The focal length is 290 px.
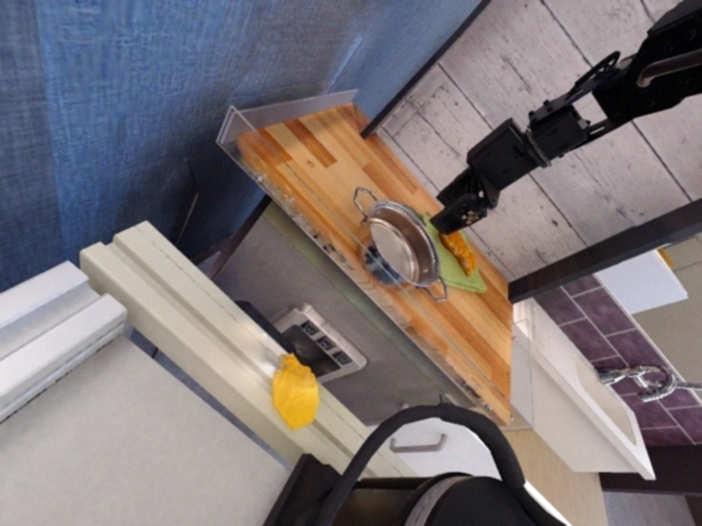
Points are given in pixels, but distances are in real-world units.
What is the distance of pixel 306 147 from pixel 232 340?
22.7cm

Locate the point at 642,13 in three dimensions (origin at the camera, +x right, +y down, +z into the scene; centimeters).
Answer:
(28.4, -24.4, 28.6)

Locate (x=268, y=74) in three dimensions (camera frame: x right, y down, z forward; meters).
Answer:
(-0.099, -0.226, 0.352)

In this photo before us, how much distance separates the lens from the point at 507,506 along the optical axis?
0.109 meters

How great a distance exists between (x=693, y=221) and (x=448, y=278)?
0.877 feet

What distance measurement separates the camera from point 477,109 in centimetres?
38.4

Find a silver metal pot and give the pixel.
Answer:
(407, 253)

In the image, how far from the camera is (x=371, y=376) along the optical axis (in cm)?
40.6

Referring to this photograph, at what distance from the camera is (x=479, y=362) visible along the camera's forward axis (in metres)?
0.333

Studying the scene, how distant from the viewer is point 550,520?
0.096 metres

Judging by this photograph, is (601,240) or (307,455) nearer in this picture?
(307,455)

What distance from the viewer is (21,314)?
0.136 metres

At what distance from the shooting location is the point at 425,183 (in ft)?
1.523

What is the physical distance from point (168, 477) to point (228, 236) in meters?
0.694

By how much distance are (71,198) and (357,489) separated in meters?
0.336

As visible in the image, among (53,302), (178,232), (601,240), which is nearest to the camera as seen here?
(53,302)

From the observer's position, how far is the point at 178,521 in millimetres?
163

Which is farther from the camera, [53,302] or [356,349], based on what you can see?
[356,349]
